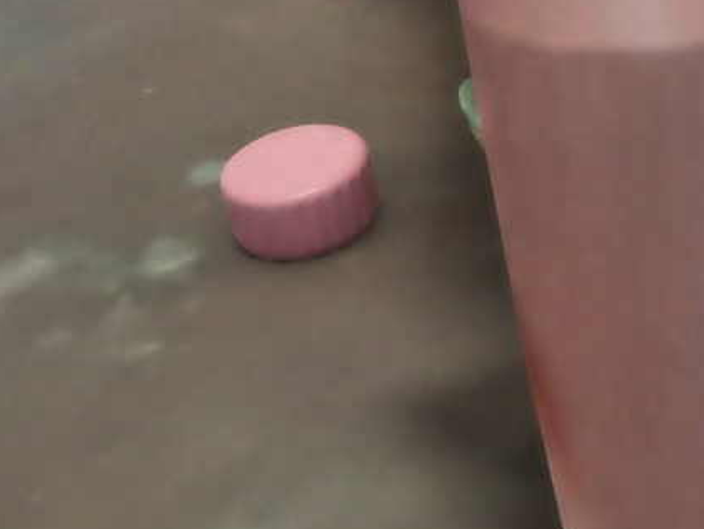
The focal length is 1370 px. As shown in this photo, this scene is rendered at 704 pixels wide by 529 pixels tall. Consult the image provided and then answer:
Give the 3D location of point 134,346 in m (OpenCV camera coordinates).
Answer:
(-0.072, 0.027, 0.452)

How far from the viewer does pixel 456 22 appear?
60.8cm

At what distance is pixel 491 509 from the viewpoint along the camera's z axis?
13.97 inches

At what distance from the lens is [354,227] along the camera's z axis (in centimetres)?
47.3

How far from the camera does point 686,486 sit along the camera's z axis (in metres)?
0.274

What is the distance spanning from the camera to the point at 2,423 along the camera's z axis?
0.433 metres

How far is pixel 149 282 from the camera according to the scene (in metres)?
0.483

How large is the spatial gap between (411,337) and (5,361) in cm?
14.0

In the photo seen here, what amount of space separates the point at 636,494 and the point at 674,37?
0.105 metres

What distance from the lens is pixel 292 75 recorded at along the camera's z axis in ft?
1.965

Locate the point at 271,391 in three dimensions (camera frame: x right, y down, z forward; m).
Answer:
(-0.025, 0.038, 0.416)

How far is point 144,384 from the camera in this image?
1.421 feet

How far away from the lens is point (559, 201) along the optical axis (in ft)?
0.812

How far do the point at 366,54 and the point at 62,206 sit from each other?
0.150 metres

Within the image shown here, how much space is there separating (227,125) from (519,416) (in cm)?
23.6

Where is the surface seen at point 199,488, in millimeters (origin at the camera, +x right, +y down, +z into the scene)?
(-43, 63, 387)
